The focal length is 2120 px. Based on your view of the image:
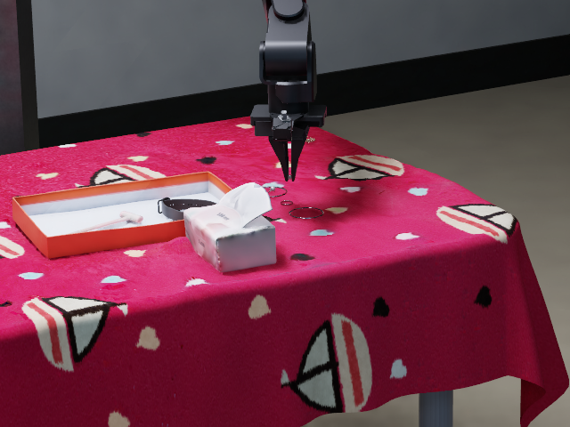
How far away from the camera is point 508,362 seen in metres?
2.98

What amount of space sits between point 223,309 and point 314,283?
0.13 m

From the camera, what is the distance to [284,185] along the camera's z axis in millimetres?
3149

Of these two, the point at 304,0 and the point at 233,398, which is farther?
the point at 304,0

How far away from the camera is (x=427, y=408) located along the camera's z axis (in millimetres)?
3065

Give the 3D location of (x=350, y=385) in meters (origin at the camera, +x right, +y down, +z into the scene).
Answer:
(0.088, 0.232, 2.857)

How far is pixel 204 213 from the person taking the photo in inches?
111.92

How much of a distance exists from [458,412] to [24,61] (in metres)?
1.14

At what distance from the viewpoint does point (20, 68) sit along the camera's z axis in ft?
11.29

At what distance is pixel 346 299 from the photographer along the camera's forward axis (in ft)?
9.27

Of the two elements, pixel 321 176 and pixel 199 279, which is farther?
pixel 321 176

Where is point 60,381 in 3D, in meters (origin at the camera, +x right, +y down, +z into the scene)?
(-0.281, 0.210, 2.654)

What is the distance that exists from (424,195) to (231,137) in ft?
1.41

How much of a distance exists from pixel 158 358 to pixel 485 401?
149.8cm

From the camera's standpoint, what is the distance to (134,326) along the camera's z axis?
2.69 meters

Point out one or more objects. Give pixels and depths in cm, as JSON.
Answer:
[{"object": "small wooden mallet", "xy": [123, 214], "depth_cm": 299.9}, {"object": "tissue pack", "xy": [237, 242], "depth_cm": 278.4}]

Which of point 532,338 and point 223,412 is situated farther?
point 532,338

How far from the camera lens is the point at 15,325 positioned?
2.62m
